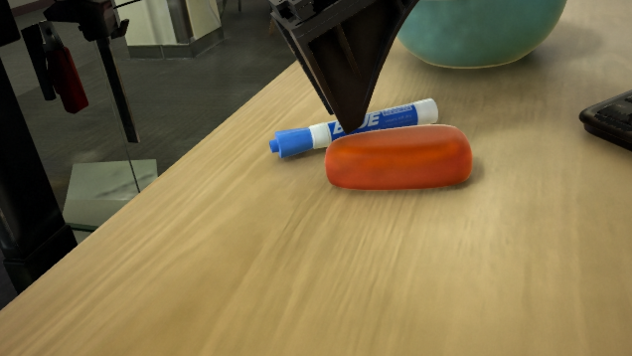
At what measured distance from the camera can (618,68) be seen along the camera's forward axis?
1.509 ft

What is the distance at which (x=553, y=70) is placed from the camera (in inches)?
18.68

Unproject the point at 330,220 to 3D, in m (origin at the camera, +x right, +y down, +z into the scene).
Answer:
(0.008, 0.023, 0.309)

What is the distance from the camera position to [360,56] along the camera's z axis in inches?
13.41

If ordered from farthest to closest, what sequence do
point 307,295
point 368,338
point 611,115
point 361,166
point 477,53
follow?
point 477,53 > point 611,115 > point 361,166 > point 307,295 > point 368,338

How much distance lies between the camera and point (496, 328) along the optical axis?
0.224 metres

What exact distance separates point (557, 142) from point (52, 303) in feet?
1.008

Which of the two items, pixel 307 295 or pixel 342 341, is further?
pixel 307 295

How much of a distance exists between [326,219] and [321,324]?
8.3 cm

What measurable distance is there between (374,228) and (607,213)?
0.118 meters

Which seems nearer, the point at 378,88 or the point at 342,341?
the point at 342,341

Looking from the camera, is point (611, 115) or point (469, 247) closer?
point (469, 247)

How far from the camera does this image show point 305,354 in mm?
224

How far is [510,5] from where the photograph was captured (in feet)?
1.450

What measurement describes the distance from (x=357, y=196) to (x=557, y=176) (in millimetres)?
115

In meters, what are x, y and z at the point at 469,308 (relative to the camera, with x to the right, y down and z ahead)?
(0.065, 0.055, 0.235)

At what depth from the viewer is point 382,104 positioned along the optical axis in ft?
1.482

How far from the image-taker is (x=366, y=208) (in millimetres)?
316

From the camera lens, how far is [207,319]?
0.249 meters

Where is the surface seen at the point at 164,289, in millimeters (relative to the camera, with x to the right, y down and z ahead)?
(-74, 54, 272)

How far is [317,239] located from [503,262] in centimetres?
9.3

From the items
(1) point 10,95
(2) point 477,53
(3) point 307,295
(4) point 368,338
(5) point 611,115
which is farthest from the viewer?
(1) point 10,95

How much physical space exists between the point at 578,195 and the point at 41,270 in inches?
22.96
